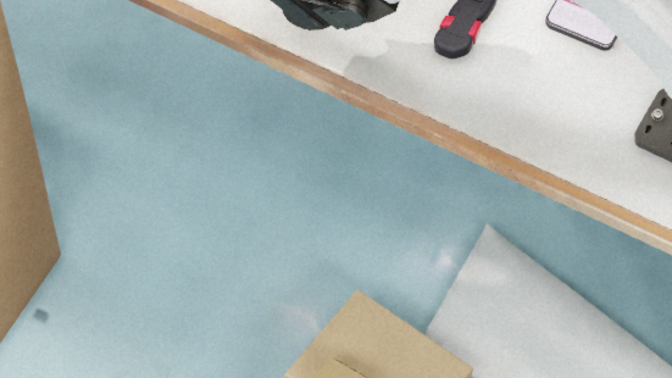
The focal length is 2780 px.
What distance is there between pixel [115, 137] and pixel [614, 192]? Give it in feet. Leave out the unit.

3.5

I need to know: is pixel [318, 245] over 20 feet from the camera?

No

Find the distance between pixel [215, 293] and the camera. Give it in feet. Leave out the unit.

11.6

